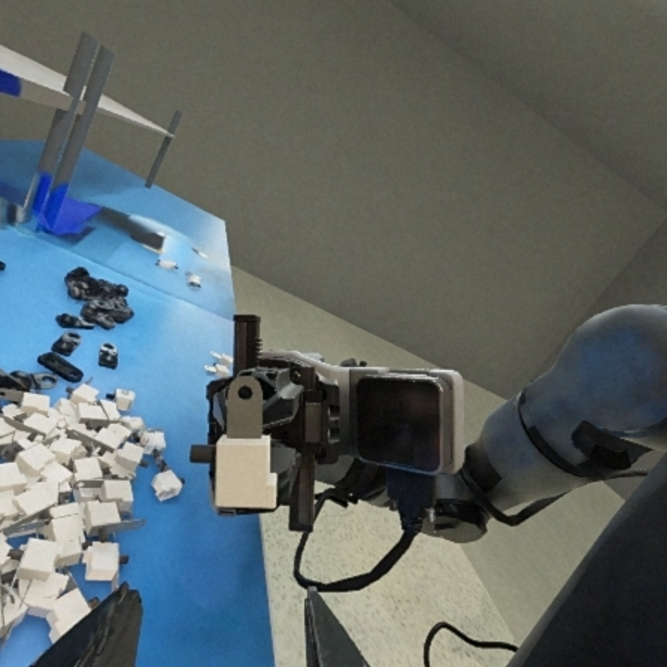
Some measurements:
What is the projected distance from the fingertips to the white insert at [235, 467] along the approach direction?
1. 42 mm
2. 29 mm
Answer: 2
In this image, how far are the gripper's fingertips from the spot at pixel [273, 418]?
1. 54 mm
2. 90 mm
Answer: 1
